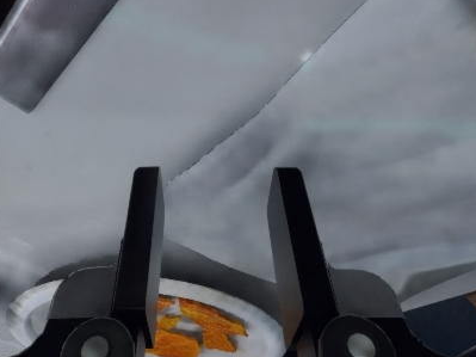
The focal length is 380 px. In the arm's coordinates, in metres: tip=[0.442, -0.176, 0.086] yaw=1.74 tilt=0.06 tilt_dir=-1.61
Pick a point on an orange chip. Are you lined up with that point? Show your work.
Orange chip: pixel (183, 345)
Where the gripper would land: (219, 128)
Error right in the picture ≈ -0.017 m
Error up in the picture ≈ -0.173 m
Picture right, in the arm's axes = (cos(yaw), sin(yaw)) = (cos(1.74), sin(1.74)) = (-0.168, 0.986)
Picture up, in the arm's axes = (-sin(yaw), cos(yaw)) = (-0.986, -0.168)
Move = error right × picture right + error up × picture up = -0.017 × (-0.168, 0.986) + (-0.173) × (-0.986, -0.168) = (0.173, 0.012) m
Target = tip + move = (0.442, -0.176) + (0.173, 0.012) = (0.615, -0.164) m
Length of the move = √(0.173² + 0.012²) = 0.173 m
Lined up (within 0.02 m)? 0.173 ≥ 0.02, so no
